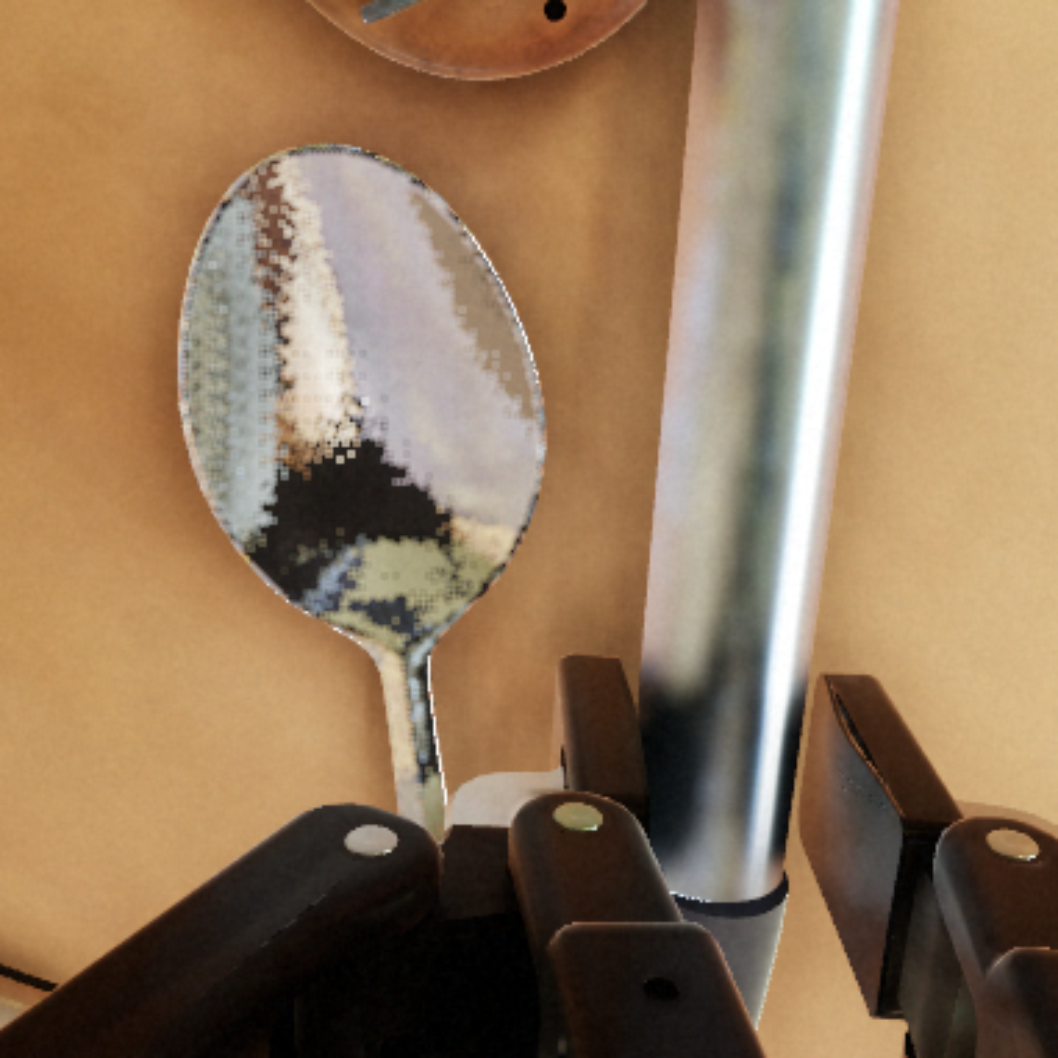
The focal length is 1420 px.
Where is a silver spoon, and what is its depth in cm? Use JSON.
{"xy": [331, 304], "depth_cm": 15.9}
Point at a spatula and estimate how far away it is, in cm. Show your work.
Pixel: (801, 265)
Edge pixels: (666, 381), (846, 404)
Apparent span = √((846 - 666)² + (404 - 381)²) = 181 px
Actual span ≈ 1.8 cm
Distance = focal length × actual span / apparent span = 1420 × 1.8 / 181 = 14.1 cm
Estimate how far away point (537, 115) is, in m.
0.162
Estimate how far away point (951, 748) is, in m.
0.183
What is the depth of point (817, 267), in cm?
13.9
